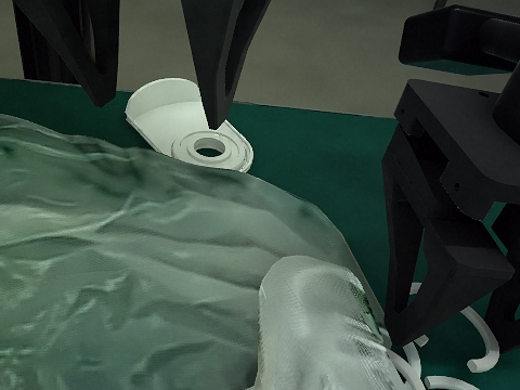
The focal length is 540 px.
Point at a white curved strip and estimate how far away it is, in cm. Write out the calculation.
Position in the image: (429, 382)
Endpoints: (424, 381), (468, 384)
Size in pixels = √((468 - 424)² + (384 - 381)²) = 44 px
True size ≈ 1.8 cm
Distance = focal length · true size / size in pixels = 540 · 1.8 / 44 = 22.1 cm
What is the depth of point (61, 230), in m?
0.258
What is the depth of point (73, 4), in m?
0.702
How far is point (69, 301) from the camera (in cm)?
23.9
